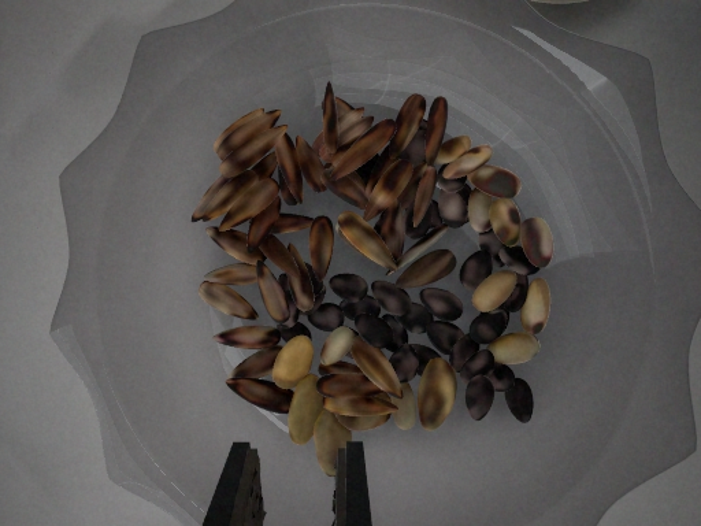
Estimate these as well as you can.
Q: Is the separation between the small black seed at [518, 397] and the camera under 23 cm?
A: Yes
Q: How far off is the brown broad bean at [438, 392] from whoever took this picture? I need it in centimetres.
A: 16.4 cm
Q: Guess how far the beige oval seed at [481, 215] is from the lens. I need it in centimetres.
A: 15.9 cm
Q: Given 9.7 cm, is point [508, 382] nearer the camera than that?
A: No
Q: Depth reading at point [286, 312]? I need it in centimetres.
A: 17.3 cm
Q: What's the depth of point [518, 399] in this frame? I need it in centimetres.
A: 15.6 cm
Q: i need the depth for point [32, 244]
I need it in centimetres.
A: 21.3 cm
